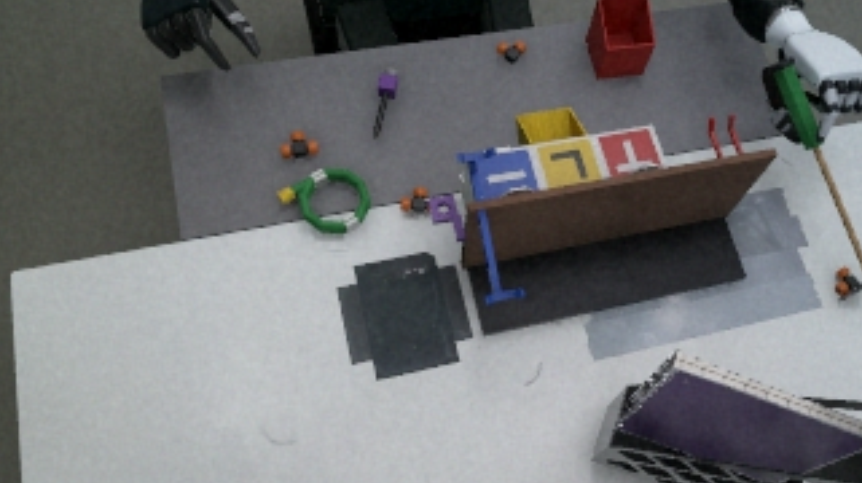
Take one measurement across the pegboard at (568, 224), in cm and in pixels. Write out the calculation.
True size ≈ 37.2 cm
Endpoints: (462, 246), (748, 189)
Apparent size = √((748 − 462)² + (246 − 189)²) = 292 px
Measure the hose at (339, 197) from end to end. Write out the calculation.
True size ≈ 8.6 cm
Endpoints: (303, 217), (364, 184)
Apparent size = √((364 − 303)² + (217 − 184)²) = 69 px
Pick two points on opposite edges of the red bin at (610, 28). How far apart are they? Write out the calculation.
True size ≈ 9.6 cm
Endpoints: (585, 39), (652, 30)
Apparent size = √((652 − 585)² + (39 − 30)²) = 68 px
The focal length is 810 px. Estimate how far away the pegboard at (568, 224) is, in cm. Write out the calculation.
Distance from the camera = focal length × true size / apparent size = 810 × 37.2 / 292 = 103.2 cm
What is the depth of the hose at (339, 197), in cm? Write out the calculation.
Distance from the camera = focal length × true size / apparent size = 810 × 8.6 / 69 = 101.0 cm
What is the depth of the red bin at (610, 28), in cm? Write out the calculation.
Distance from the camera = focal length × true size / apparent size = 810 × 9.6 / 68 = 114.4 cm
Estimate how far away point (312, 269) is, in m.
1.009
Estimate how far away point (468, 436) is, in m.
0.963
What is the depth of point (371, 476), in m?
0.929
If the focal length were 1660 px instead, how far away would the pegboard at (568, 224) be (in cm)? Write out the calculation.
Distance from the camera = focal length × true size / apparent size = 1660 × 37.2 / 292 = 211.5 cm
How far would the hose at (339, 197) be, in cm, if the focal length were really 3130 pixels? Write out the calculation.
Distance from the camera = focal length × true size / apparent size = 3130 × 8.6 / 69 = 390.1 cm
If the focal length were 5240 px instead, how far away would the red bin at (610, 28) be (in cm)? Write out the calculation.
Distance from the camera = focal length × true size / apparent size = 5240 × 9.6 / 68 = 739.8 cm
